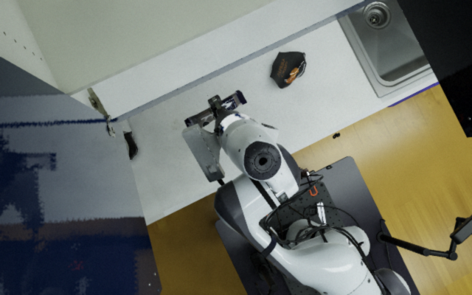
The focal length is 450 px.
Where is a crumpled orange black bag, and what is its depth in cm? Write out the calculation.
Pixel: (287, 66)
Endpoints: (284, 88), (292, 51)
Apparent size = sqrt((292 - 284)^2 + (88 - 51)^2) = 38 px
True size ≈ 15.0 cm
Distance from the camera = focal length * true size / apparent size = 450 * 15.0 / 38 = 177.6 cm
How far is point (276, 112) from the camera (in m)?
1.74
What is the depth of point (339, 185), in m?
1.75
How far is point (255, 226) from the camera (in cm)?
86.6
